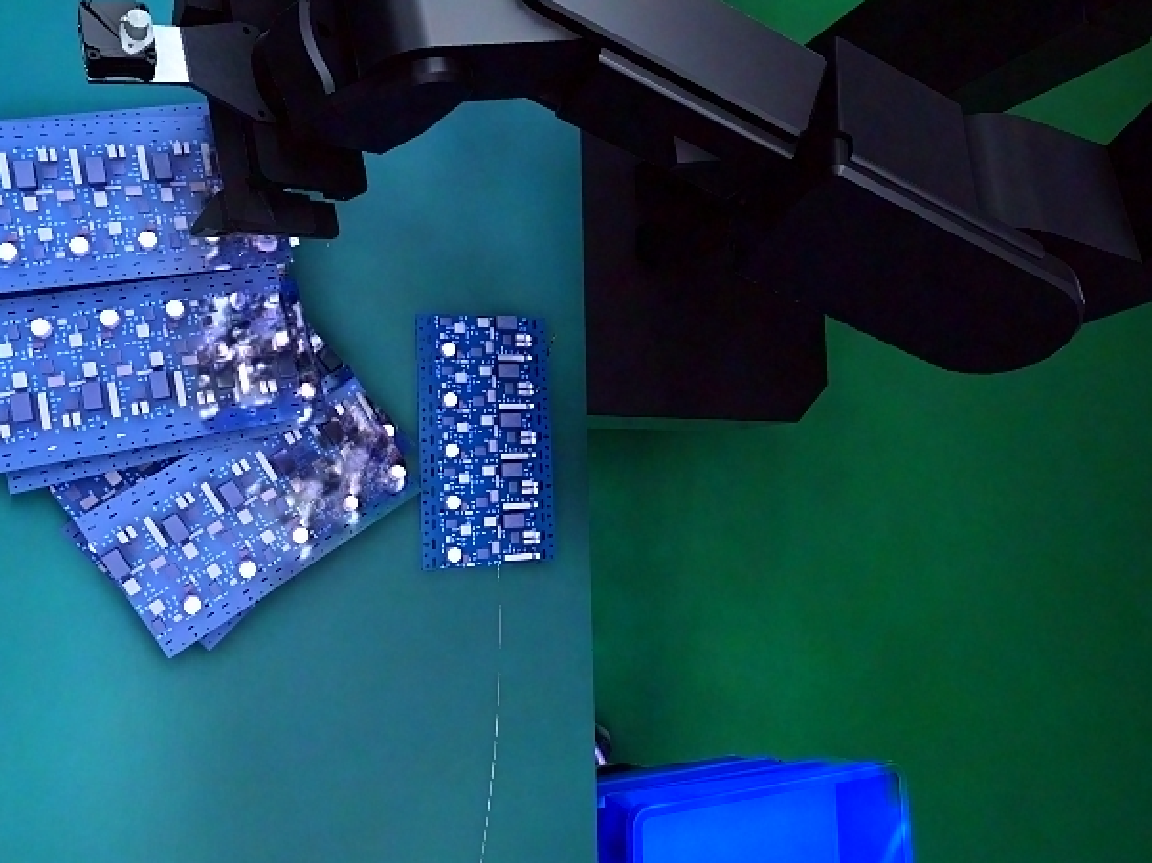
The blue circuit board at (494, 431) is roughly 10.3 cm across.
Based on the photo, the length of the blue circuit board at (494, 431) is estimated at 18.8 cm.
